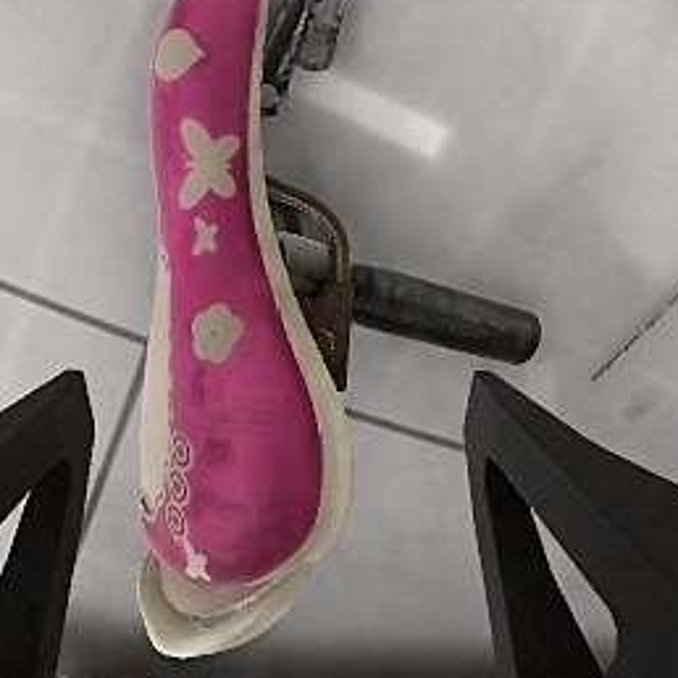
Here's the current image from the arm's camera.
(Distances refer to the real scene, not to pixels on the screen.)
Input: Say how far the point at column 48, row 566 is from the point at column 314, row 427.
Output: 105 mm
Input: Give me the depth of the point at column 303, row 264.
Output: 228 mm
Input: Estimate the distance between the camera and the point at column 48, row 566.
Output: 102 mm
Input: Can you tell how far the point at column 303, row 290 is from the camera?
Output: 230 mm
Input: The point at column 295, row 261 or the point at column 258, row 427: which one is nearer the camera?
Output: the point at column 258, row 427
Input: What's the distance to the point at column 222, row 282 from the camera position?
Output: 201 mm
